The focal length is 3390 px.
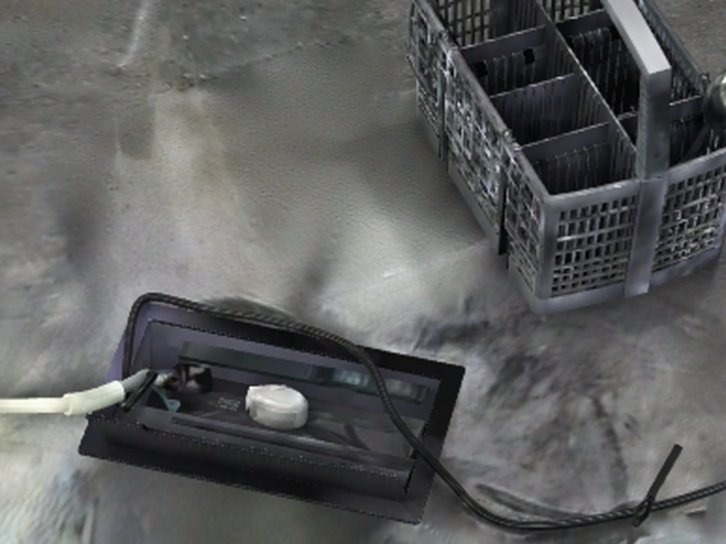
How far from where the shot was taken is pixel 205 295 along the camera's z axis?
7.516 ft

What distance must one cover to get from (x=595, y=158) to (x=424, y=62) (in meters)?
0.15

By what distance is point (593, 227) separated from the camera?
2237 mm

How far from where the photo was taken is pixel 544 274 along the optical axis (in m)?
2.25

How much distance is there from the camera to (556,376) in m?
2.25

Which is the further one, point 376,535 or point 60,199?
point 60,199

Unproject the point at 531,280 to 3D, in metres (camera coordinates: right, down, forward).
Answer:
(0.113, 0.006, 2.278)

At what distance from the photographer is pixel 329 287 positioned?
229.8 centimetres

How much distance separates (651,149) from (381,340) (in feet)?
0.75

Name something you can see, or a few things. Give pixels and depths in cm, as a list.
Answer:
- white cable [105,396]: 220.0 cm
- black power cord [650,507]: 216.8 cm
- grey cutlery basket [539,186]: 220.0 cm

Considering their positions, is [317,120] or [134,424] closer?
[134,424]

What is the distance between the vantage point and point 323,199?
2354 millimetres

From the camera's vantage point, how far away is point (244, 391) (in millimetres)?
2275

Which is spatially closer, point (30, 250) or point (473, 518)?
point (473, 518)

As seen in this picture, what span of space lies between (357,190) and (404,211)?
0.123 ft

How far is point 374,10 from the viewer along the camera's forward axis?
2.48 meters

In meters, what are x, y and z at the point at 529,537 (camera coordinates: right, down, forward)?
(0.106, 0.169, 2.159)

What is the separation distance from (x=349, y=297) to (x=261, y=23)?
0.27 meters
